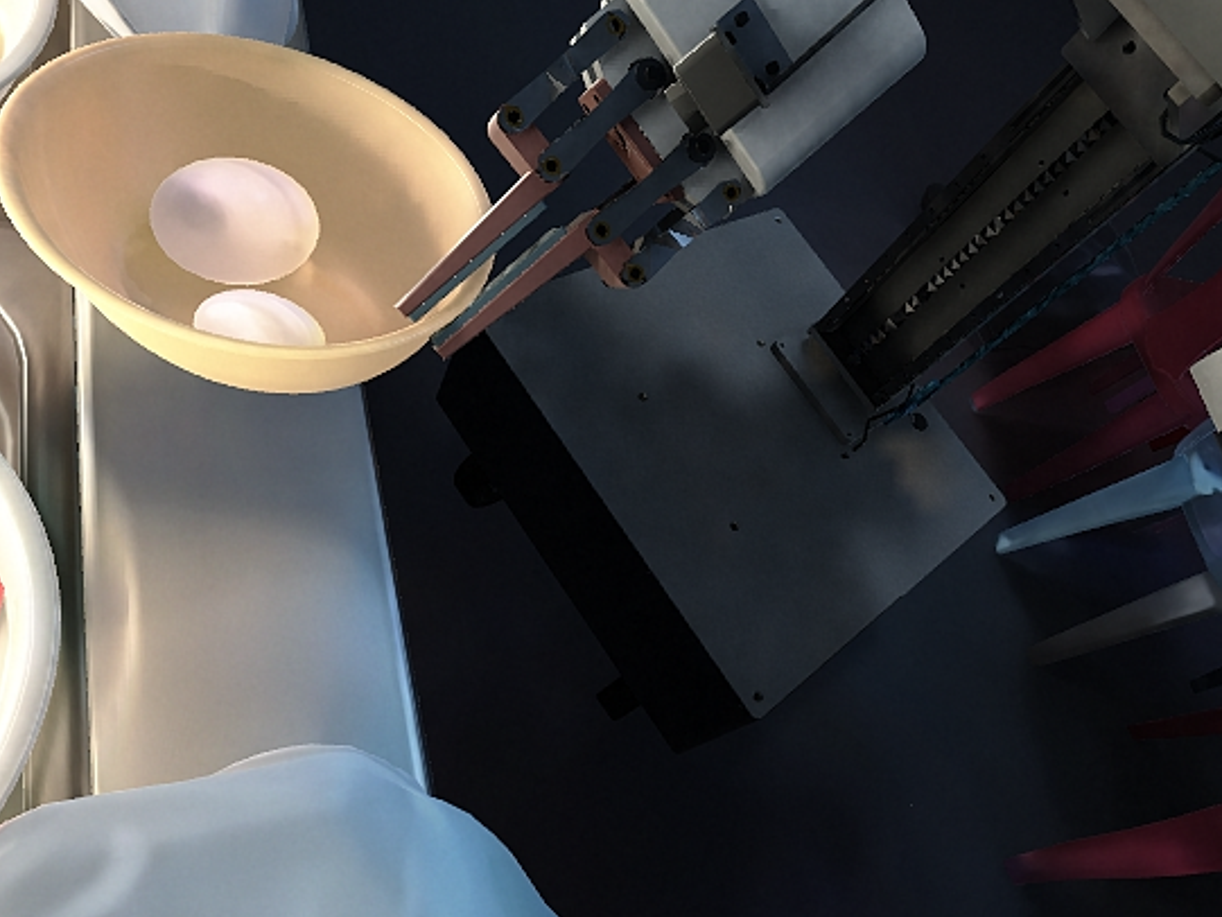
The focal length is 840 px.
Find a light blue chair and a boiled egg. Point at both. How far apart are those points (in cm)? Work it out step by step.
Light blue chair: at (1182, 482), depth ≈ 147.1 cm
Boiled egg: at (217, 206), depth ≈ 29.4 cm
Difference in the image plane ≈ 104.6 cm
Depth difference = 147.1 − 29.4 = 117.7 cm
Total distance = √(difference in the image plane² + depth difference²) = √(104.6² + 117.7²) = 157.5 cm
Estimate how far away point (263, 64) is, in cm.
31.1
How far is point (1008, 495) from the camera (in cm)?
184.5
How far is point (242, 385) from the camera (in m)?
0.281
